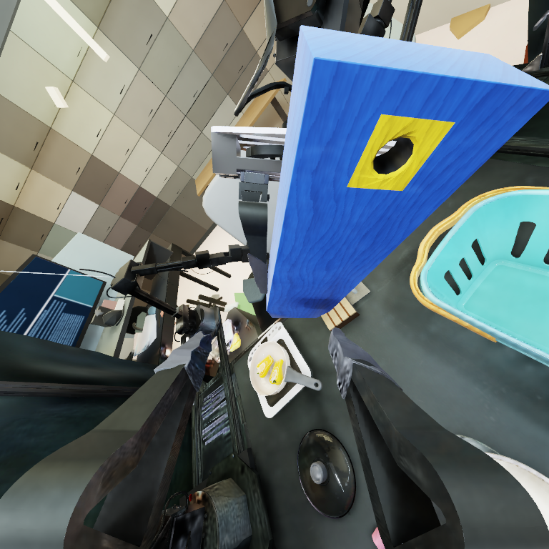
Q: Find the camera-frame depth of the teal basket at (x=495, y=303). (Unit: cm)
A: around 30 centimeters
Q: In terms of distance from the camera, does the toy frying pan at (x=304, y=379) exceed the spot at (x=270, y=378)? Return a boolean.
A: false
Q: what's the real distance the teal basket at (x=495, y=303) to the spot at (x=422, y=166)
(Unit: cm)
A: around 39 centimeters
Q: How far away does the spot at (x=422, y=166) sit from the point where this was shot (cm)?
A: around 6 centimeters
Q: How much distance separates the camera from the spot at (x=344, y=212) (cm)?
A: around 8 centimeters
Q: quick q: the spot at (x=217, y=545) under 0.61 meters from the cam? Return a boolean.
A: true
